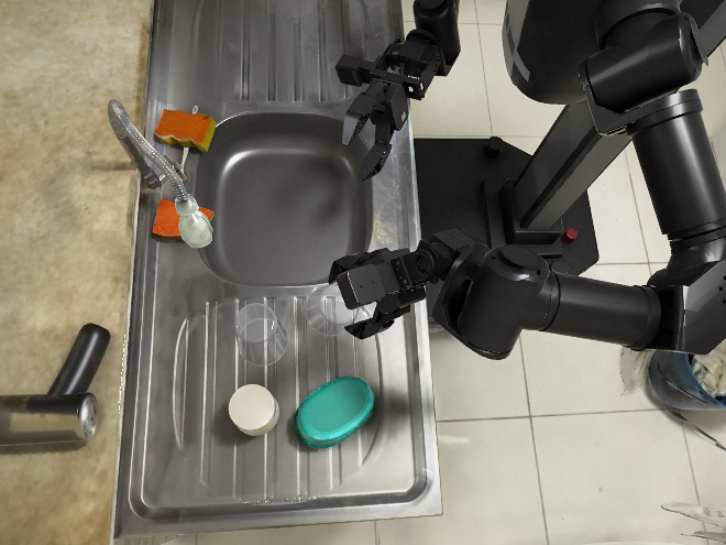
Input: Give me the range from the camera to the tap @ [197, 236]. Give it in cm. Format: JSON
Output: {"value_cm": 74.8}
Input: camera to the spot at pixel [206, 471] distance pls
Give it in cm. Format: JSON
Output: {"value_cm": 99.5}
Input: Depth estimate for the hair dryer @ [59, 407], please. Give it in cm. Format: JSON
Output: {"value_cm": 75.0}
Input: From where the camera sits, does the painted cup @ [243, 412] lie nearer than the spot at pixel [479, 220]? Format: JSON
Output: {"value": true}
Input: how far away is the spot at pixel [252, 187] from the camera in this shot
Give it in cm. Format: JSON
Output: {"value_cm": 128.7}
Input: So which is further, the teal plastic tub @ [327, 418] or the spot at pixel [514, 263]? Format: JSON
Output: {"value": "teal plastic tub @ [327, 418]"}
